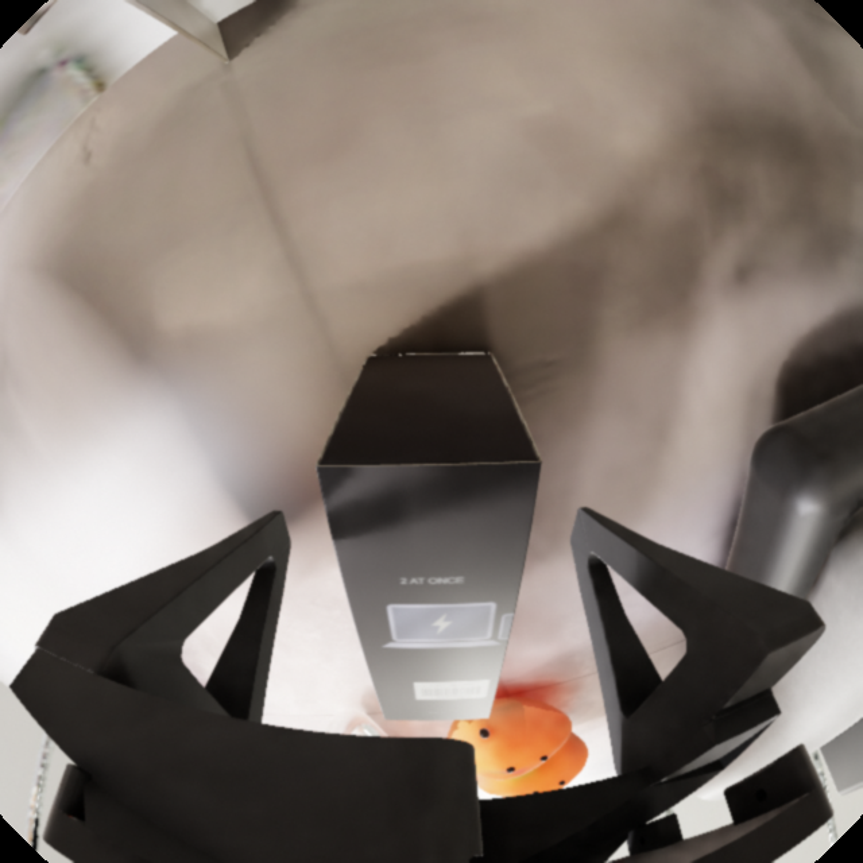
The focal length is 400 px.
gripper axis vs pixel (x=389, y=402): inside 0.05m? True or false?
True
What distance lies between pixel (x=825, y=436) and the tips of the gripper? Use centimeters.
19.5cm
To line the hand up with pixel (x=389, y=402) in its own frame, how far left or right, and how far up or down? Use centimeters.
1.4cm to the left, then 2.5cm up
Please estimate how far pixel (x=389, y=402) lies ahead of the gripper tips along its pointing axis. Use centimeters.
3.7cm
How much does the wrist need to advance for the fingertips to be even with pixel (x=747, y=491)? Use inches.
1.6in
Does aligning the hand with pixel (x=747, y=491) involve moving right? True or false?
True
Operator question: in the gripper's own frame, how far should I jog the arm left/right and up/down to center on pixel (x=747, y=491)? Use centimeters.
17.5cm to the right, then 2.8cm down
